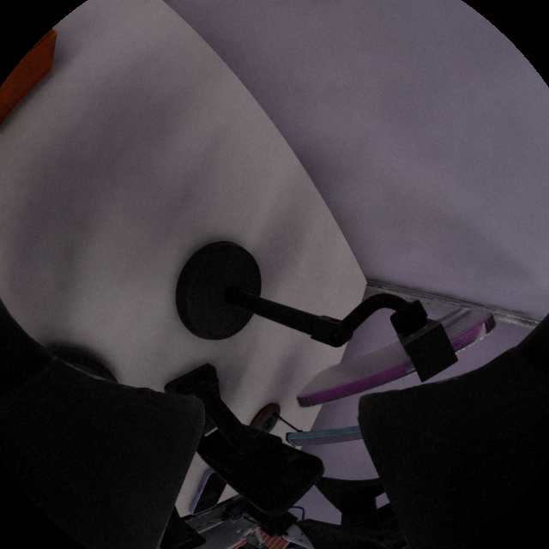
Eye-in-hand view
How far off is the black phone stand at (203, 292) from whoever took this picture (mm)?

~217 millimetres

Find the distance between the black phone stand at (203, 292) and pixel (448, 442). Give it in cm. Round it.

~22 centimetres

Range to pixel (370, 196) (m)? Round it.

~0.38 metres

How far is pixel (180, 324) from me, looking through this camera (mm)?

~222 millimetres

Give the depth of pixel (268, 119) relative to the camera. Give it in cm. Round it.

~26 centimetres

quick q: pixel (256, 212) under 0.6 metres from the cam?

yep

